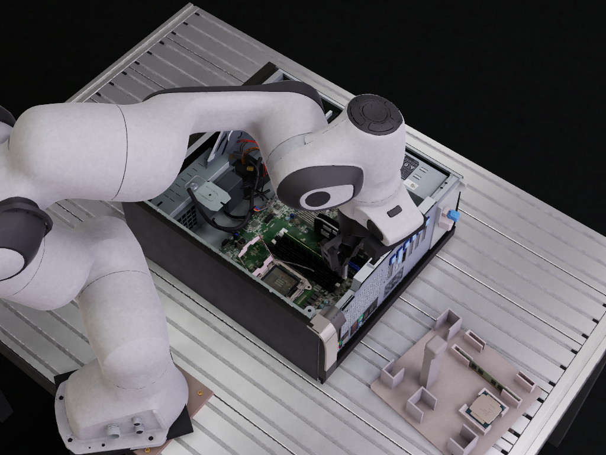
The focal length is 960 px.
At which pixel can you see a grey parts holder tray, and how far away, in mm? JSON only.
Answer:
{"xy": [445, 394], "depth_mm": 1655}

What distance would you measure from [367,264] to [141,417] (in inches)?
17.63

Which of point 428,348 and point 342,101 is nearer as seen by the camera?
point 428,348

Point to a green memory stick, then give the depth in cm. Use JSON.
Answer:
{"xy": [487, 378], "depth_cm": 166.0}

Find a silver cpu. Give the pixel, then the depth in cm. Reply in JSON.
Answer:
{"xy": [490, 407], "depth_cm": 162.3}

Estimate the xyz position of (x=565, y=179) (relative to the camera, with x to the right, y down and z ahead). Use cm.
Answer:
(80.1, -14.5, 292.5)

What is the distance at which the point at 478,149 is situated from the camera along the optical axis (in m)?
2.995

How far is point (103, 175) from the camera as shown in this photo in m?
1.041

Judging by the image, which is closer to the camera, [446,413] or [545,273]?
[446,413]

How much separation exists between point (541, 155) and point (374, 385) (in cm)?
153.8

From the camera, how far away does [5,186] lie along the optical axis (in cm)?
102.8

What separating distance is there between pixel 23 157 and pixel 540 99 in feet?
7.812

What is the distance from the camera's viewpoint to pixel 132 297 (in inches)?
51.30

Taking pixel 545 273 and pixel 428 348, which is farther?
pixel 545 273

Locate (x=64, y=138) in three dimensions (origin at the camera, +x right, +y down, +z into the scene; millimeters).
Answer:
(-253, -94, 1016)

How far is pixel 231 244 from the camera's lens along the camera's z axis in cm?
181.1

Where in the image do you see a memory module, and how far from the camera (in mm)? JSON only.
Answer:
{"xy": [296, 243], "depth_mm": 1786}

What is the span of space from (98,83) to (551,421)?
1175 mm

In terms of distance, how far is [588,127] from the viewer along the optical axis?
3.049m

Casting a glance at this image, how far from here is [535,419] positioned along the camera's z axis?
1.636 metres

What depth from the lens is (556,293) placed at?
1.781 meters
